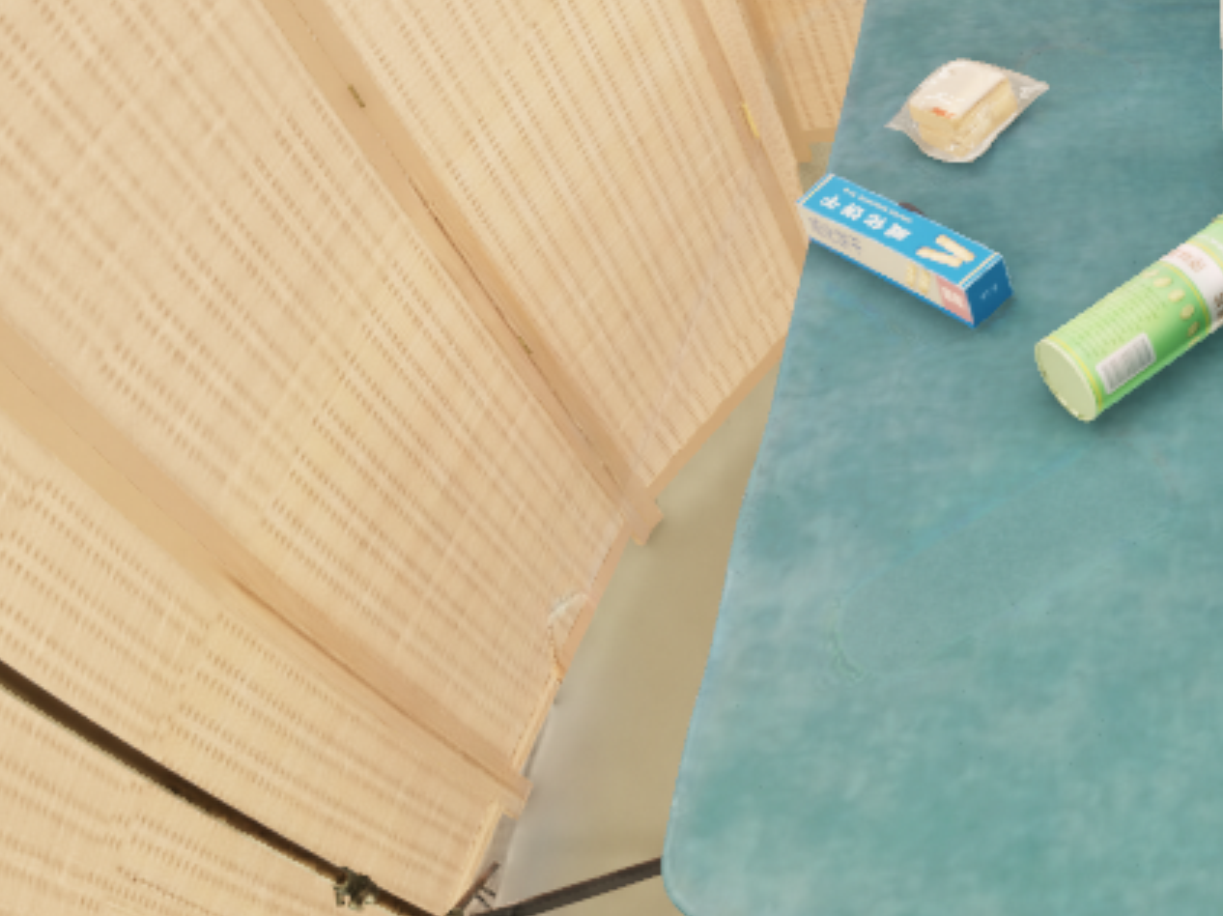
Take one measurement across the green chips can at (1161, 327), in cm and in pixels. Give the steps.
Actual size ≈ 6.5 cm
Edges: (1130, 280), (1179, 353)
Size in the image = √((1179 − 1130)² + (353 − 280)²) = 88 px
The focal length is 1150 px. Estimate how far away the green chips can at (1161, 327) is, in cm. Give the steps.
Depth = focal length × actual size / size in the image = 1150 × 6.5 / 88 = 84.9 cm
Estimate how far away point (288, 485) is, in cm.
122.2
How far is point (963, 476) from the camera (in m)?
0.851
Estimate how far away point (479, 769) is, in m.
1.599
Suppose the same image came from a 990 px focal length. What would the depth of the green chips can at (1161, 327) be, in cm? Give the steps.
Depth = focal length × actual size / size in the image = 990 × 6.5 / 88 = 73.1 cm
